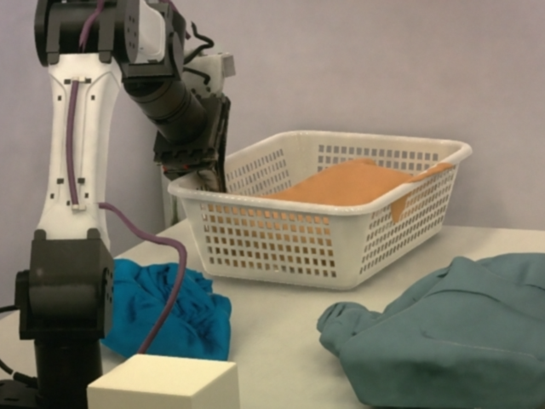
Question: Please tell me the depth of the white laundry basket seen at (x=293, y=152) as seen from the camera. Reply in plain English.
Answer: The z-distance from the camera to the white laundry basket seen at (x=293, y=152) is 2.64 m.

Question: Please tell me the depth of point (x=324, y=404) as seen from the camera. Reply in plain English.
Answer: The z-distance from the camera to point (x=324, y=404) is 1.97 m.

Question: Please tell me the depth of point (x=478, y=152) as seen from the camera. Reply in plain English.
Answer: The z-distance from the camera to point (x=478, y=152) is 2.59 m.

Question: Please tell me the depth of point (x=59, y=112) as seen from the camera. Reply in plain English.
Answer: The z-distance from the camera to point (x=59, y=112) is 2.00 m.

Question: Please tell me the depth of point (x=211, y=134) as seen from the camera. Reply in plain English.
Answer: The z-distance from the camera to point (x=211, y=134) is 2.40 m.

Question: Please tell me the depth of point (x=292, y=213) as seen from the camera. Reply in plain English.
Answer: The z-distance from the camera to point (x=292, y=213) is 2.31 m.

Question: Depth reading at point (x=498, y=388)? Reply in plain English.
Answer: Measured from the camera, point (x=498, y=388) is 1.90 m away.

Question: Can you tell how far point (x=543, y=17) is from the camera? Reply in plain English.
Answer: From the lens, point (x=543, y=17) is about 2.52 m away.

